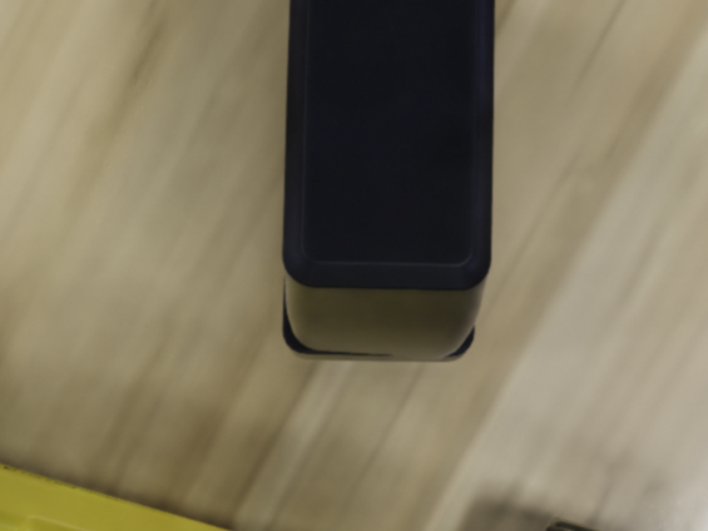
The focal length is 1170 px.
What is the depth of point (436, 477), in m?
0.247
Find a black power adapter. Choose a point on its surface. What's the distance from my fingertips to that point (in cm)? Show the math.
Where the fingertips would meet: pixel (374, 475), depth ≈ 12.5 cm
Black power adapter: pixel (380, 53), depth ≈ 16.8 cm
Ahead = object depth − fingertip depth = 16.8 − 12.5 = 4.3 cm
Right of the fingertips ≈ 0.1 cm
Down from the fingertips ≈ -5.8 cm
Straight-line distance = √(ahead² + right² + down²) = √(4.3² + 0.1² + (-5.8)²) = 7.2 cm
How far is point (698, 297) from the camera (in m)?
0.243
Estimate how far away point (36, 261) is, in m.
0.242
